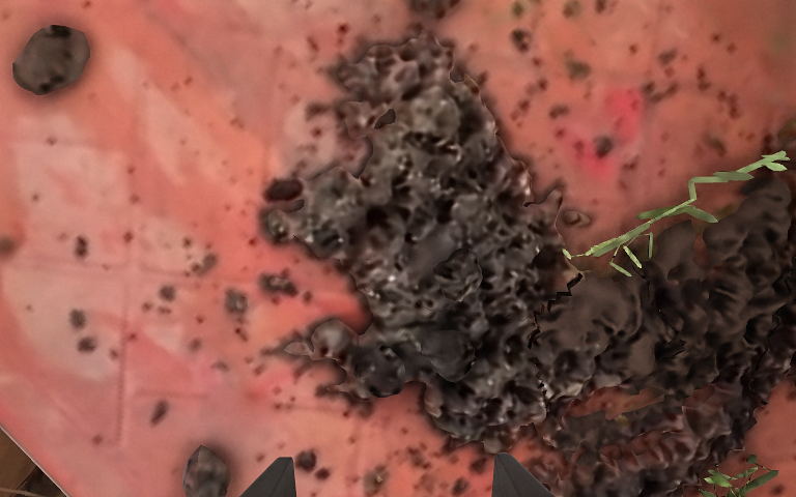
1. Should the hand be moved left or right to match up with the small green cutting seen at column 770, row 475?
Right
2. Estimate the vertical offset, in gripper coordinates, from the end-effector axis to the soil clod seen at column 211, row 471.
6.3 centimetres down
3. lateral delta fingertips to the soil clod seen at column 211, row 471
6.9 centimetres left
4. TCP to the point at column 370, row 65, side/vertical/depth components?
0.7 centimetres left, 8.3 centimetres up, 10.5 centimetres forward
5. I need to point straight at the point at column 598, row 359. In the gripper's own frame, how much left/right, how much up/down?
7.9 centimetres right, 2.4 centimetres down
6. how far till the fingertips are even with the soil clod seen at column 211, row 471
Approximately 6.6 centimetres
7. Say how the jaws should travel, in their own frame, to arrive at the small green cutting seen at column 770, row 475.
14.8 centimetres right, 6.8 centimetres down, 6.7 centimetres forward
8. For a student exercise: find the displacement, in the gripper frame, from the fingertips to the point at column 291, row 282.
3.9 centimetres left, 0.4 centimetres up, 9.3 centimetres forward
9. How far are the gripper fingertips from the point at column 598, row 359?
Approximately 11.5 centimetres
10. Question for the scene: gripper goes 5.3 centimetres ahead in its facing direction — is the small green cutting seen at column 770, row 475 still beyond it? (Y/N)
Y
